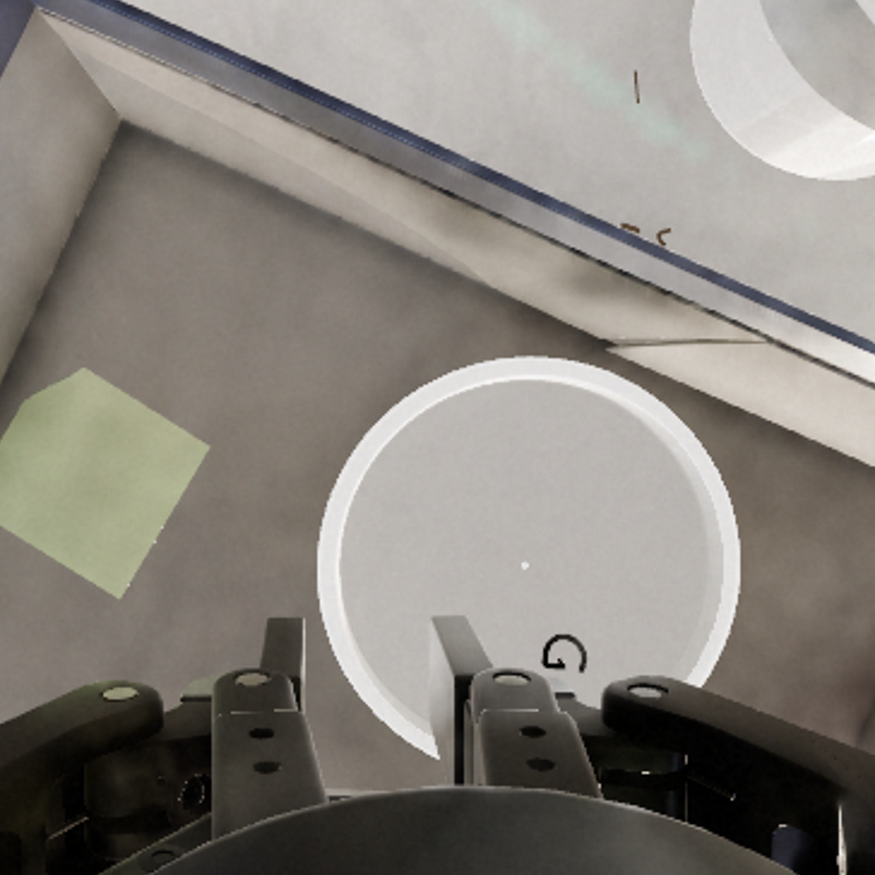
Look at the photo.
Please report the distance between the lens and the point at (x=493, y=131). Answer in inches.
11.2 inches
The point at (x=493, y=131) — left of the gripper or not? Answer yes or no.
No
Straight-line distance, gripper fingertips to the point at (x=772, y=657), in inches?
6.0 inches
Which way in the onboard image, up or down, gets the tool pointing at the point at (x=493, y=131)?
Up
